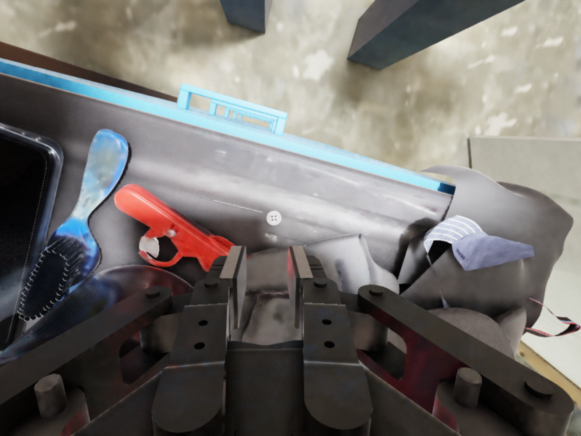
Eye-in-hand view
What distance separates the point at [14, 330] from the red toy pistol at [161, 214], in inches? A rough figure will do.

6 in

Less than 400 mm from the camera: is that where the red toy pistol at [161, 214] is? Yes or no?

yes

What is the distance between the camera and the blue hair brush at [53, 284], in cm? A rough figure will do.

22 cm

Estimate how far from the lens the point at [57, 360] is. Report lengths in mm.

75 mm

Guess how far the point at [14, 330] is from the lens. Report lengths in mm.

240 mm

